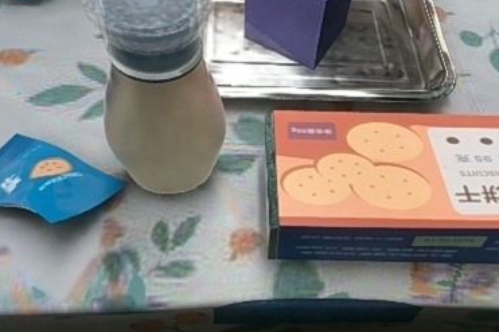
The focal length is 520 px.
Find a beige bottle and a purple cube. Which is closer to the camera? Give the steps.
Beige bottle: at (160, 128), depth ≈ 28.9 cm
Purple cube: at (297, 23), depth ≈ 40.5 cm
Compare the depths: 28.9 < 40.5
Closer: beige bottle
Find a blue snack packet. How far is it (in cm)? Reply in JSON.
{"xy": [18, 183], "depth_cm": 31.7}
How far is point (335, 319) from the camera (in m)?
0.346
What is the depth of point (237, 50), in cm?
43.8
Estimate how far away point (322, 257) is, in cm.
33.4
